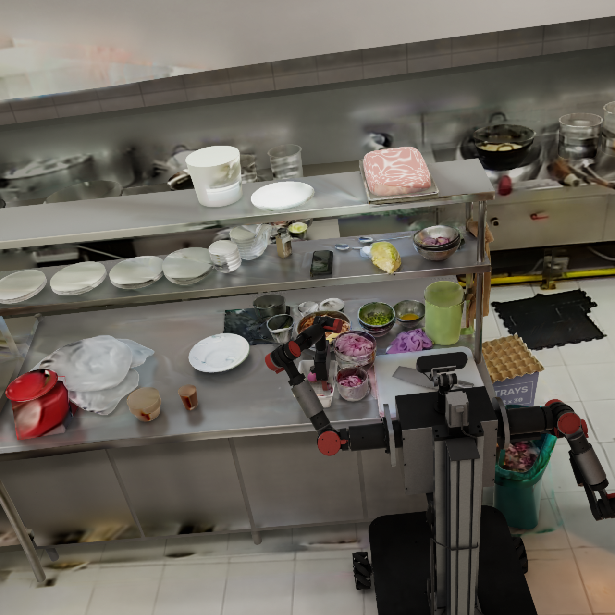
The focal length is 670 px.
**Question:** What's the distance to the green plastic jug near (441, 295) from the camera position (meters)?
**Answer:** 2.8 m.

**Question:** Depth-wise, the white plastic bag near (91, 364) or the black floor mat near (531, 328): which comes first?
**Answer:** The white plastic bag.

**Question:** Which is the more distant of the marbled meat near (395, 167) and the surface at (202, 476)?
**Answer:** The surface at (202, 476).

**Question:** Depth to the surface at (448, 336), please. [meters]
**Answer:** 2.8 m.

